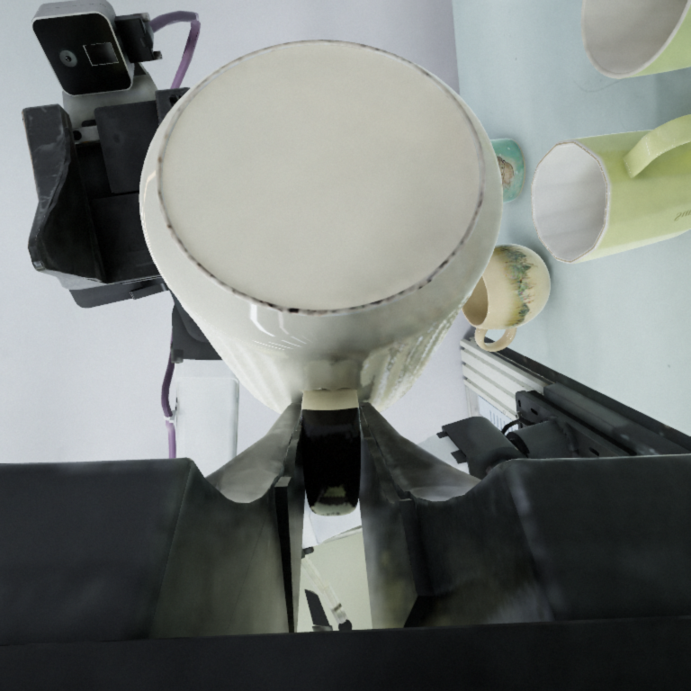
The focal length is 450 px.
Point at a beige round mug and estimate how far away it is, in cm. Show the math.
Location: (502, 302)
Edges: (481, 347), (533, 251)
Span in the image = √((533 - 481)² + (347 - 251)²) = 109 px
Actual span ≈ 13.3 cm
Distance = focal length × actual span / span in the image = 450 × 13.3 / 109 = 54.9 cm
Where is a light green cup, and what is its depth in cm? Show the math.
Location: (634, 173)
Edges: (604, 134), (628, 249)
Span in the image = √((628 - 604)² + (249 - 134)²) = 117 px
Actual span ≈ 7.8 cm
Distance = focal length × actual span / span in the image = 450 × 7.8 / 117 = 30.0 cm
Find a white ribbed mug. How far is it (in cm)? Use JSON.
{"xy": [336, 174], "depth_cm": 10.1}
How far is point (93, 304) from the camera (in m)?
0.361
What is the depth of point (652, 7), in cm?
28.9
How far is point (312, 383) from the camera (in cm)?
11.7
